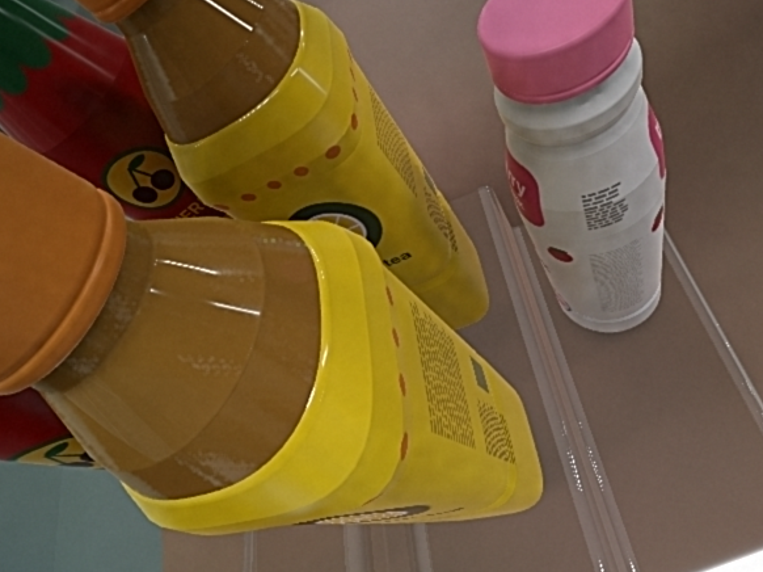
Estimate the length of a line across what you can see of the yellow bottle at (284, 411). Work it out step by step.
Real size ≈ 5.4 cm
Endpoints: (278, 221), (289, 524)
Size in the image = √((289 − 278)² + (524 − 221)²) = 303 px
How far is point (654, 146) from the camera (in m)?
0.15
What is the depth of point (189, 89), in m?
0.12
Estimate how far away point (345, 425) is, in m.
0.07
